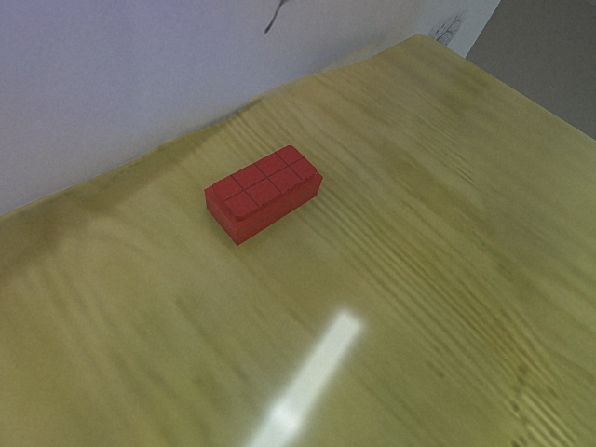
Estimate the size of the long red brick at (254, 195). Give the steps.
Physical span: about 6.5 cm
Opposite edges: (216, 220), (309, 161)
Span in pixels = sqrt((309 - 216)^2 + (220 - 161)^2) = 110 px
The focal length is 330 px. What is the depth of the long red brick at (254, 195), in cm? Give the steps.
Depth = focal length * physical span / span in pixels = 330 * 6.5 / 110 = 19.5 cm
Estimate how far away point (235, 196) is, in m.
0.18
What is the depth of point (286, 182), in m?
0.19
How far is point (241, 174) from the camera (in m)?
0.18
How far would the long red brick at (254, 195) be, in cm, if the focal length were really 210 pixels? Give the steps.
Depth = focal length * physical span / span in pixels = 210 * 6.5 / 110 = 12.4 cm
